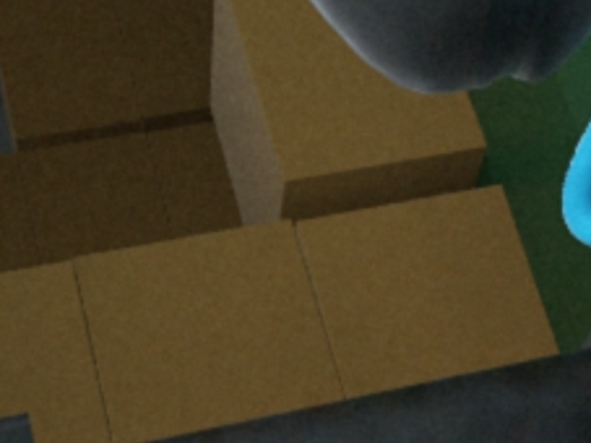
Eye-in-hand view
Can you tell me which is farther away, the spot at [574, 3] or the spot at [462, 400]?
The spot at [462, 400].
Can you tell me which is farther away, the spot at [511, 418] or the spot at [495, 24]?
The spot at [511, 418].
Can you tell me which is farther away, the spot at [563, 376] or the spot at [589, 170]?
The spot at [563, 376].
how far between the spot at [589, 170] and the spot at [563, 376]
Roughly 0.245 m.
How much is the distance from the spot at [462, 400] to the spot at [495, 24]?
Roughly 0.429 m.
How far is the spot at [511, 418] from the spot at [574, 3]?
Roughly 0.431 m.
